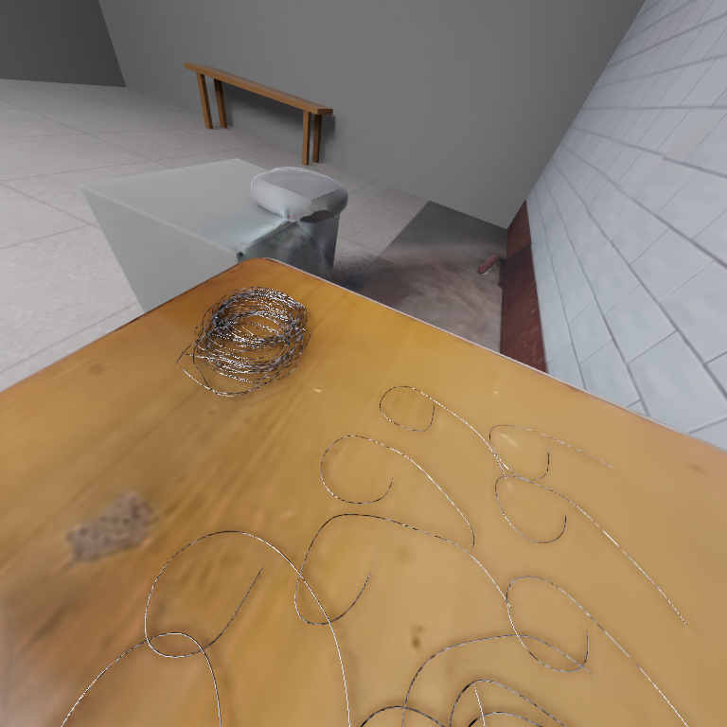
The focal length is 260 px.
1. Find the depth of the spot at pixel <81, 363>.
20.3 cm
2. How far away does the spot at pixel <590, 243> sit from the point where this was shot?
96.2 cm
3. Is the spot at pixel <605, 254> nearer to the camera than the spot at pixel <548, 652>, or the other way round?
the spot at pixel <548, 652>
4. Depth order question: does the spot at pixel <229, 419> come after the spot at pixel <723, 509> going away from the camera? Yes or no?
no
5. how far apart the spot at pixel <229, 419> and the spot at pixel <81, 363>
12.4 cm
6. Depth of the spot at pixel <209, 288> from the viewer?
29.0 cm
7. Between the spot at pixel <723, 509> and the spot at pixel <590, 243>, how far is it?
104.8 cm
